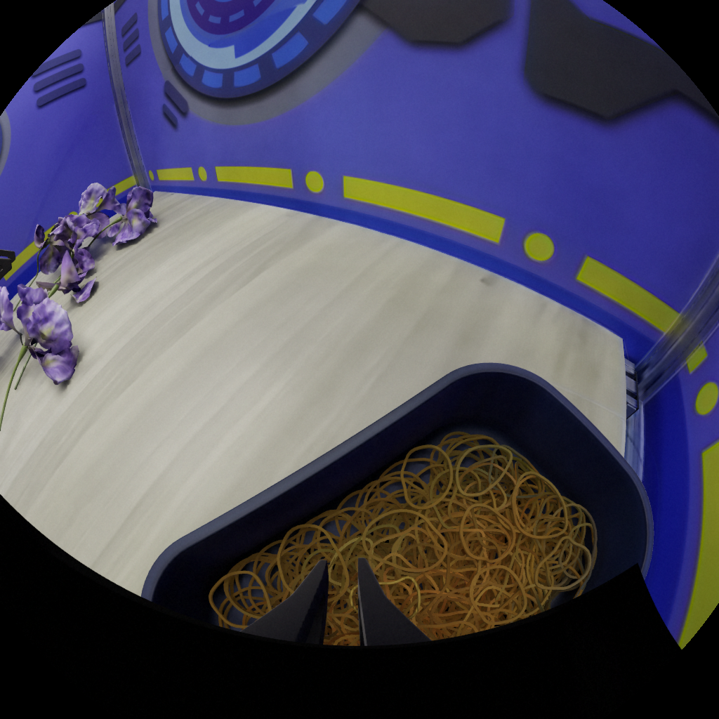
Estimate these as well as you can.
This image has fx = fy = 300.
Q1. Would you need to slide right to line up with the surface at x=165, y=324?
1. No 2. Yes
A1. 1

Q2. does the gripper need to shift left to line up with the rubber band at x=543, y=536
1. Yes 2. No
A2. 2

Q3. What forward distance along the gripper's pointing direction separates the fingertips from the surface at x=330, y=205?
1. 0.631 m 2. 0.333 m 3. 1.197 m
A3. 2

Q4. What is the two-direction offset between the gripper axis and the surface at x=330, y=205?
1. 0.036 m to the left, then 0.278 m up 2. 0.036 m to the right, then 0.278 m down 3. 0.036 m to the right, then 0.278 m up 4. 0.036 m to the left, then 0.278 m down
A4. 1

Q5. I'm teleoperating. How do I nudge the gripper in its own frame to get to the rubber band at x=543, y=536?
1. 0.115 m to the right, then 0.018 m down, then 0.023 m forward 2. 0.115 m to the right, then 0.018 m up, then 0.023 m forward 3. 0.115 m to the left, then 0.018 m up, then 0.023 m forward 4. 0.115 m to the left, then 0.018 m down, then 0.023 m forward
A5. 1

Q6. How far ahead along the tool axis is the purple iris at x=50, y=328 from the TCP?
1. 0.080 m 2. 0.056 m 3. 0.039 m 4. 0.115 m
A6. 4

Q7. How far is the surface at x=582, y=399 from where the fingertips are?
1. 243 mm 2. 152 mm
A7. 1

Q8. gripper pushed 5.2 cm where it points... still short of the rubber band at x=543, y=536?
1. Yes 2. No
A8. 2

